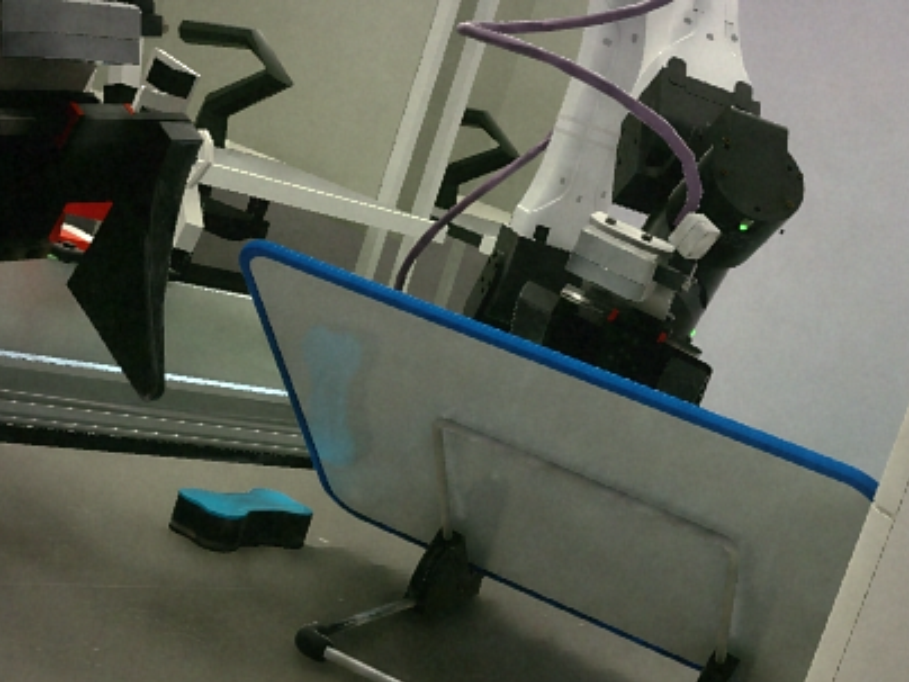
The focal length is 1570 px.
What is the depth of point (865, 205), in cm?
136.6
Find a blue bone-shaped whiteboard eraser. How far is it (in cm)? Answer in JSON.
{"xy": [235, 525], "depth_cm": 75.5}
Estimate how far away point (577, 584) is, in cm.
75.2
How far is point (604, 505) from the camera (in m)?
0.68
